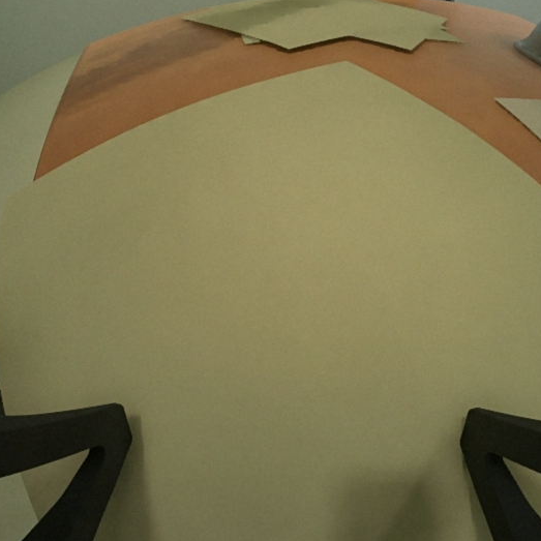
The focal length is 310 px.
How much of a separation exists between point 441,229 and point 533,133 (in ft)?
0.49

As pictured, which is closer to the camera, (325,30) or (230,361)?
(230,361)

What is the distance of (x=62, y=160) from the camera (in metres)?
0.17

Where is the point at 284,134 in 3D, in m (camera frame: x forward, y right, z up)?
(0.150, 0.007, 0.071)

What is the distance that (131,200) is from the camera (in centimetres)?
13.3

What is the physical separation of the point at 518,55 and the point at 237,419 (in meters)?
0.53

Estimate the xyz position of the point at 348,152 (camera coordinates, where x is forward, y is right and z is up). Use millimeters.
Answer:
(140, 38, 58)

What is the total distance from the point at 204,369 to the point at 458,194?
5.09 inches

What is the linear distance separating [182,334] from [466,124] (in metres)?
0.20

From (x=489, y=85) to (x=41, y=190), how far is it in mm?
360

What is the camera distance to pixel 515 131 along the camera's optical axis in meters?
0.15

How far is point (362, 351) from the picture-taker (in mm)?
91

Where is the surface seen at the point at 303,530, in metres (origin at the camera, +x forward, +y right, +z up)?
(0.065, 0.006, -0.073)

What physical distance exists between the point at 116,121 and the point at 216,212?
13.2 centimetres

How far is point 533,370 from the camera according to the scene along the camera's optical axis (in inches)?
3.02

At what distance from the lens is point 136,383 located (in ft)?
0.30

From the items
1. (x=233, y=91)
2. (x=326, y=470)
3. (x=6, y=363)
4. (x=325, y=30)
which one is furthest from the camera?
(x=325, y=30)

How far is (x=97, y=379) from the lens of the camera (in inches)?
3.65

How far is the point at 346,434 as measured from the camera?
79 millimetres

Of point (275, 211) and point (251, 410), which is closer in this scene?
point (251, 410)

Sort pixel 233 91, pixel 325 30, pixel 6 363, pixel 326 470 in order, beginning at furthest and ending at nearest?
1. pixel 325 30
2. pixel 233 91
3. pixel 6 363
4. pixel 326 470

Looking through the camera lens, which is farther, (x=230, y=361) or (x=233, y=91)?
(x=233, y=91)

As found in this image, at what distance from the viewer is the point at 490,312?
0.09 metres
